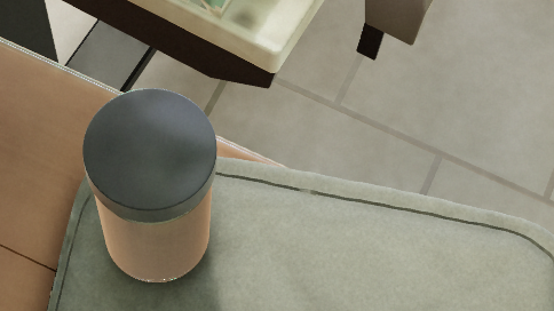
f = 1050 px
Question: The jar seen at <147, 170> — depth (cm)? Digits only.
Answer: 34.0

Question: Range to pixel <363, 98> (cm)? Digits only.
Answer: 145.8

Question: distance camera pixel <433, 126>
[cm] Digits only.
Answer: 145.1

Question: I want to know how far pixel <283, 8> is from the camera. [cm] Digits only.
Answer: 63.4

